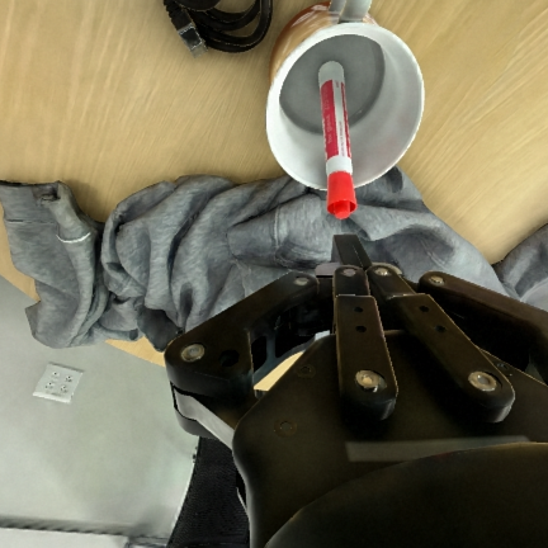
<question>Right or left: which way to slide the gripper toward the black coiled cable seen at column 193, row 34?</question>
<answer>Left</answer>
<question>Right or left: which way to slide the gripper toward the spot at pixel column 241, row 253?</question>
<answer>Left</answer>
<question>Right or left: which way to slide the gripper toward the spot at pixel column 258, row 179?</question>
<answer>Left</answer>
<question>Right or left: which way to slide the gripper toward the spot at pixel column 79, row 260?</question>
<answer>Left</answer>
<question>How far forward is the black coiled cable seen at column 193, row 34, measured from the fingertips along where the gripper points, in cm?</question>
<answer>About 12.3 centimetres</answer>
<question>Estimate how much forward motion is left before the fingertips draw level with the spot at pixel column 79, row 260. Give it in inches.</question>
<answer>About 5.5 inches</answer>
